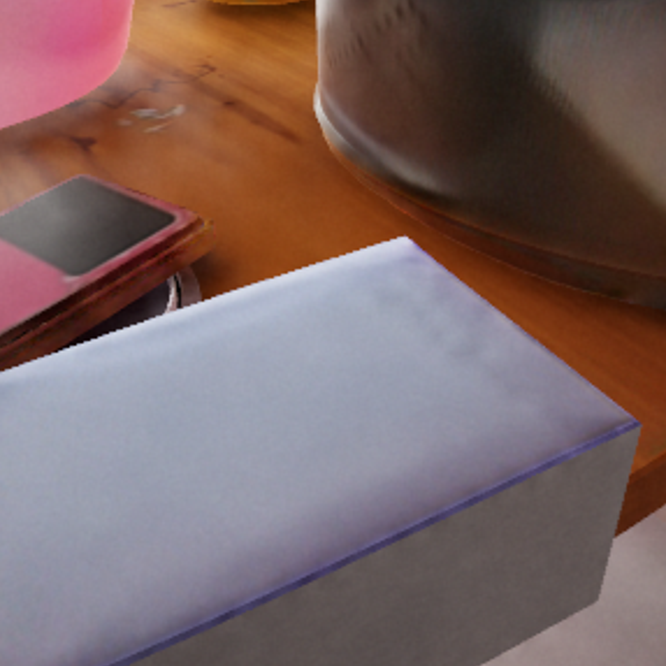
- how far behind the point at [623, 110], depth-wise, is the point at [177, 258]?
- 1.7 inches
- Distance of the box seen at [295, 465] from camera < 3 inches? Reply YES or NO.
- NO
- Please tell me the depth of the point at [186, 467] as seen from the camera.
- 6.2 inches
- Judge whether the point at [404, 365] lies more than 3.8 inches away from the camera. Reply YES or NO.
- YES
